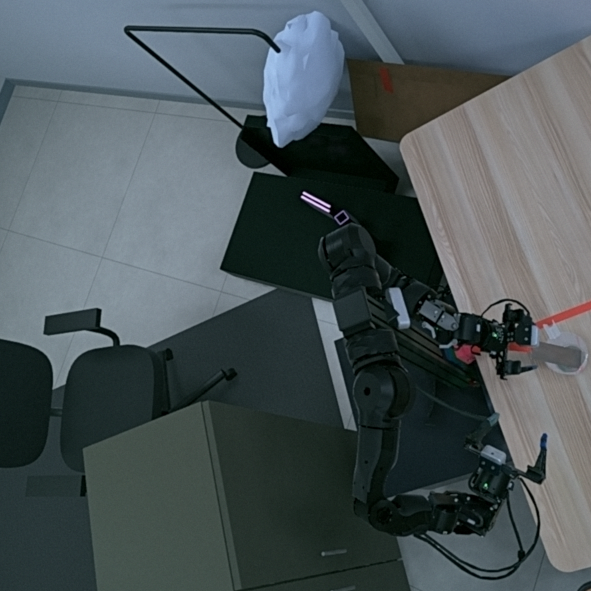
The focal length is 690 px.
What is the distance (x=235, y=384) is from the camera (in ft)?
9.667

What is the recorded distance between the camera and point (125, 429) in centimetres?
256.1

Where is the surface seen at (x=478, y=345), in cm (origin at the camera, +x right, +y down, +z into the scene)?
(38.4, 10.5, 144.6)

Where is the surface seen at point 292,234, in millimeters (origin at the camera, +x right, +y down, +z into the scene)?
(-11, -251, 2856)

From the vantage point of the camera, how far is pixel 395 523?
49.39 inches

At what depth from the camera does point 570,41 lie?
1917mm

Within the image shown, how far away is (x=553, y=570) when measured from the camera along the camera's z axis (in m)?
2.177

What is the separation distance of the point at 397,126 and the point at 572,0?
2.609 feet

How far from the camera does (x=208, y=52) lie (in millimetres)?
2838

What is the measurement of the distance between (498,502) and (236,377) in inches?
68.61

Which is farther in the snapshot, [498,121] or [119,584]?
[498,121]

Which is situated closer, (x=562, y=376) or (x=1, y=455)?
(x=562, y=376)

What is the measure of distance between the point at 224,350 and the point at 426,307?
5.459ft

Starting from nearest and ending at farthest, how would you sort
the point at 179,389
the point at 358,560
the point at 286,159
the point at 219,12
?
the point at 358,560, the point at 219,12, the point at 286,159, the point at 179,389

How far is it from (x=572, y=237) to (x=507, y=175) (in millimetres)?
241

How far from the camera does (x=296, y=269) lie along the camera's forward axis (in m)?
2.802

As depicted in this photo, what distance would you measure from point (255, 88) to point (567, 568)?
2.292 metres

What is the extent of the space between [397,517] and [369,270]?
0.467m

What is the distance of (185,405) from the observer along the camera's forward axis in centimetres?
291.1

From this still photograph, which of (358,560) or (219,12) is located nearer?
(358,560)

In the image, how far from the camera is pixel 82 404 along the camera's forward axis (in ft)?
8.856

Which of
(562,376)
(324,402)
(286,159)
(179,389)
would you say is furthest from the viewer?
(179,389)

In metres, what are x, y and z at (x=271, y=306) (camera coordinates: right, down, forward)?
(-0.102, 0.045, 2.956)
